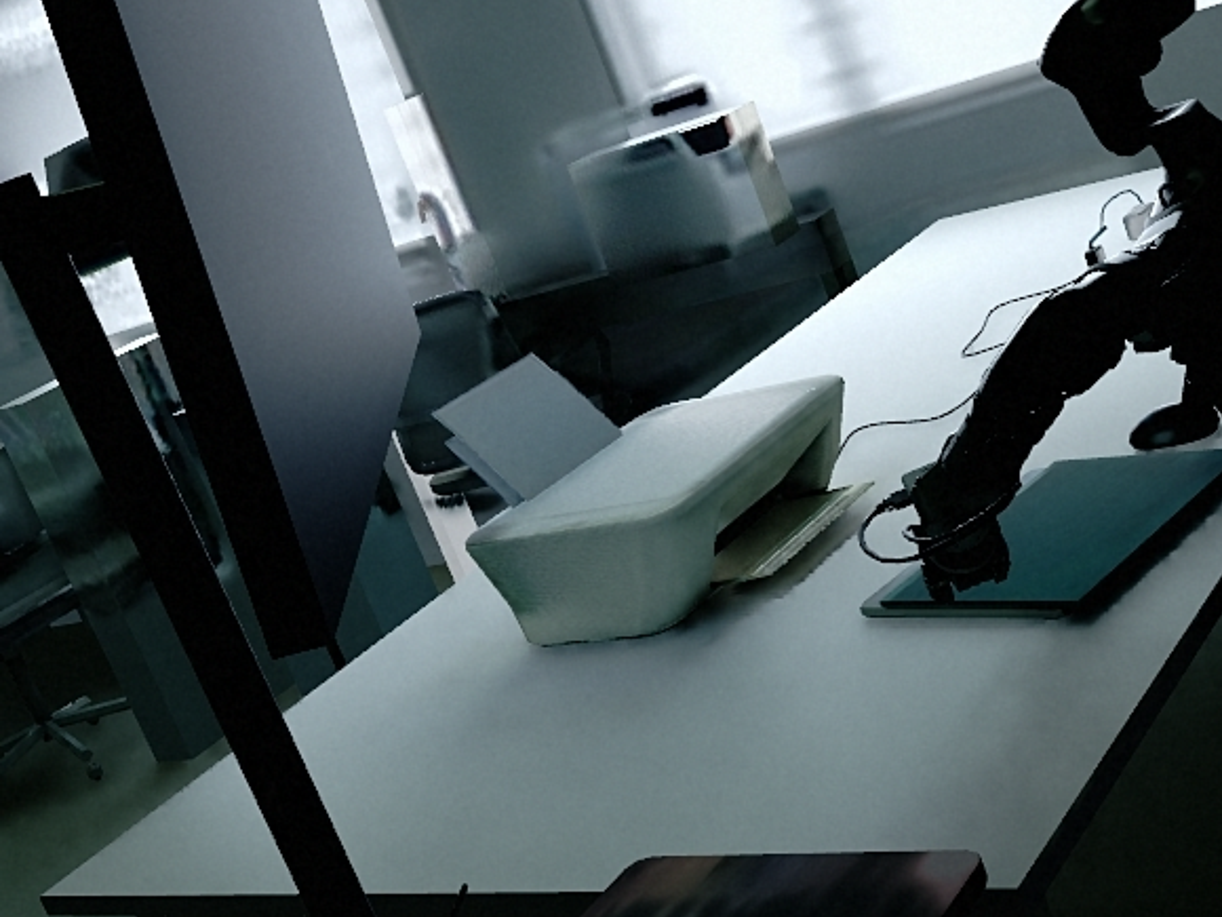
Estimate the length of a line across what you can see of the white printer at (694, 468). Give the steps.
Real span: about 44.6 cm
Endpoints: (491, 519), (840, 433)
Span in the image = sqrt((840 - 491)^2 + (519 - 433)^2) = 359 px
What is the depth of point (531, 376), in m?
2.477
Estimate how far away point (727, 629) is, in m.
2.093
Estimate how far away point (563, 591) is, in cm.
219.2
